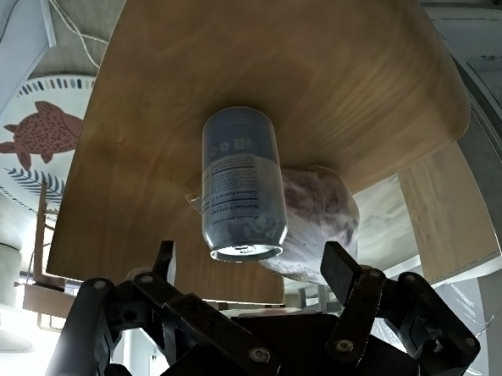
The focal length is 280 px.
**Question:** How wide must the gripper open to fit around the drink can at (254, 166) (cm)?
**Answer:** About 6.2 cm.

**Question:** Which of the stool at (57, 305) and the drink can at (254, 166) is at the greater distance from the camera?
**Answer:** The stool.

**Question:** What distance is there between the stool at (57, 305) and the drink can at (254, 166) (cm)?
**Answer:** About 137.7 cm.

